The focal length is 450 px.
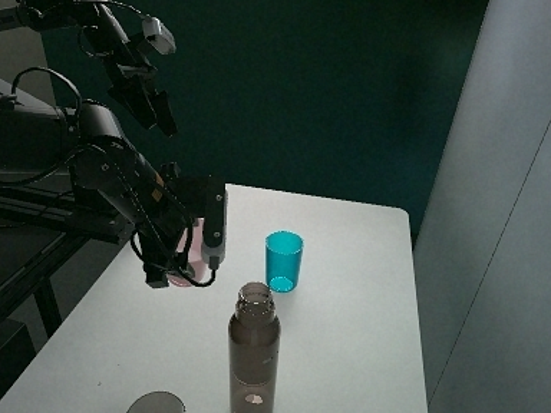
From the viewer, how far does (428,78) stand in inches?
76.44

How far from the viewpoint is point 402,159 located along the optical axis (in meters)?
2.161

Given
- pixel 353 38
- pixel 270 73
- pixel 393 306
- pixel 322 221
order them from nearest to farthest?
pixel 393 306 < pixel 322 221 < pixel 353 38 < pixel 270 73

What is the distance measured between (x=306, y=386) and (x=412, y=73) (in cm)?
162.6

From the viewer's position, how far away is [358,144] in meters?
2.179

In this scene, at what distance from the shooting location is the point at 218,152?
2410 mm

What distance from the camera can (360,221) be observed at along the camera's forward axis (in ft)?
3.479

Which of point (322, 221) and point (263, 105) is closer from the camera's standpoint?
point (322, 221)

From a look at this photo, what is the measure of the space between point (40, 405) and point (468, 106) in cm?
103.0

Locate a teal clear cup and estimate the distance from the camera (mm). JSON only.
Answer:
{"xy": [287, 244], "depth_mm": 849}

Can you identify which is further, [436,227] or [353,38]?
[353,38]

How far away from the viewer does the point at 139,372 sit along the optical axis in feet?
2.227

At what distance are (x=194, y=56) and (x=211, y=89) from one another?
0.175 metres

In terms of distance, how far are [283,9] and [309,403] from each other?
1735mm

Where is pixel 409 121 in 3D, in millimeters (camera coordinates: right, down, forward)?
(614, -391, 2057)

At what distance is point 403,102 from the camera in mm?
2021

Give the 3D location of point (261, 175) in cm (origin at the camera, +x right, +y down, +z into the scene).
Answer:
(-7.4, -16.7, 241.3)

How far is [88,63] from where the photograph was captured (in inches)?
92.12

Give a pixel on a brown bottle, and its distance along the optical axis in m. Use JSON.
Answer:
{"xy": [250, 317], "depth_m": 0.514}
